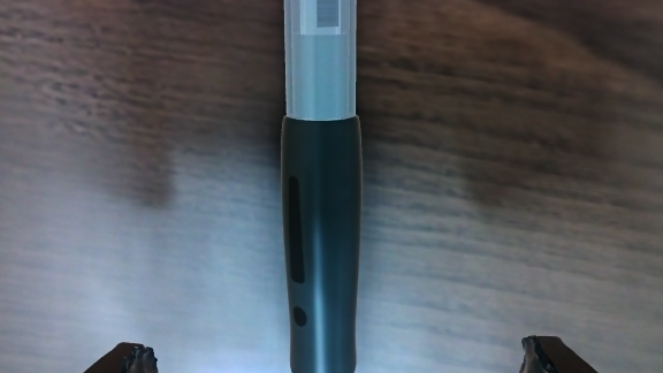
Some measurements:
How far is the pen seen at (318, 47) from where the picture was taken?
10.2 cm

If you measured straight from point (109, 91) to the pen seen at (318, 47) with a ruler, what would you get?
3.4 cm

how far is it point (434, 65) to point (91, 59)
5.1 cm

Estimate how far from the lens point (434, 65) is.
11.3 cm

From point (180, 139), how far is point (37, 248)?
3.0 cm

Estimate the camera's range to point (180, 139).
11.7 cm

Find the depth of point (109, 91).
11.5 cm

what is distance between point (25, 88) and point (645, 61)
9.2 cm

